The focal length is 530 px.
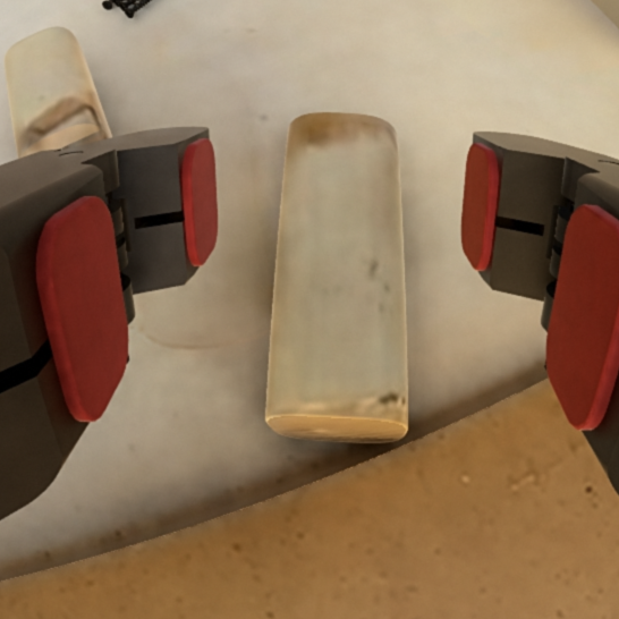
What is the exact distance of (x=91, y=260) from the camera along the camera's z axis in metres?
0.08

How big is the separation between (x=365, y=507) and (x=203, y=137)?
132 mm

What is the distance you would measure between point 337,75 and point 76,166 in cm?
21.9

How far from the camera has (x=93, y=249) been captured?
0.08 meters

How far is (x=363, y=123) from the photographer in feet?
0.66

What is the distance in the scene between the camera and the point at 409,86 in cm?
26.9

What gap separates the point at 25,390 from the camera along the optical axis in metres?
0.07

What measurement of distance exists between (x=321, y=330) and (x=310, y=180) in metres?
0.06

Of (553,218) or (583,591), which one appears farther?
(583,591)

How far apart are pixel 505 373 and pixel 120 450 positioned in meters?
0.16

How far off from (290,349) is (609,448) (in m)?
0.11

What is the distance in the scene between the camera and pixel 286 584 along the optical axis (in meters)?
0.17

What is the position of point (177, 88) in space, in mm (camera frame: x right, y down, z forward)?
(-76, -124, 276)

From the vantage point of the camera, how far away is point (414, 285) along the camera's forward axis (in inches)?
8.85

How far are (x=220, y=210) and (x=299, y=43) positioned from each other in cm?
12.4

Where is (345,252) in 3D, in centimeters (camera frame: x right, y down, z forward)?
(1.2, -1.9, 17.9)

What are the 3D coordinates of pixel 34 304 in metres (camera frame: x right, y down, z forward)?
(-0.037, -0.001, 0.066)

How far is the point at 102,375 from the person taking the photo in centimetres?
8.4

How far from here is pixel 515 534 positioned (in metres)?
0.17
